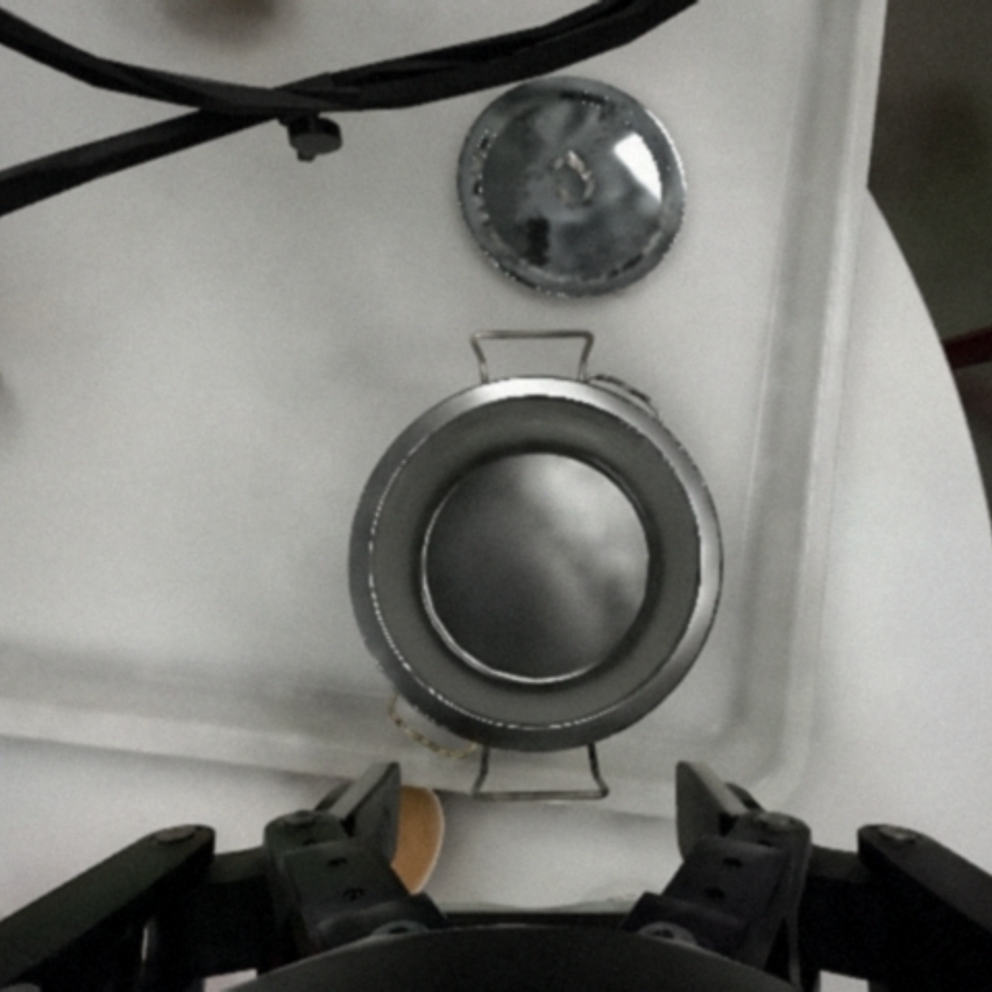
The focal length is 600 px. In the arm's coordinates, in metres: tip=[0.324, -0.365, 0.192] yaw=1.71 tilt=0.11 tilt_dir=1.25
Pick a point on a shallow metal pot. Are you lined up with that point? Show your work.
Shallow metal pot: pixel (552, 507)
Where the gripper would land: (519, 701)
Error right in the picture ~ 0.009 m
Error up in the picture ~ 0.078 m
Picture right, in the arm's axes = (cos(yaw), sin(yaw)) = (cos(1.71), sin(1.71)) = (-0.139, 0.990)
Picture up, in the arm's axes = (-sin(yaw), cos(yaw)) = (-0.990, -0.139)
Move = error right * picture right + error up * picture up = 0.009 * (-0.139, 0.990) + 0.078 * (-0.990, -0.139) = (-0.078, -0.002) m
New position = tip + move = (0.324, -0.365) + (-0.078, -0.002) = (0.246, -0.367) m
Distance to move = sqrt((-0.078)**2 + (-0.002)**2) = 0.078 m
Lined up (within 0.02 m)? 0.078 >= 0.02, so no
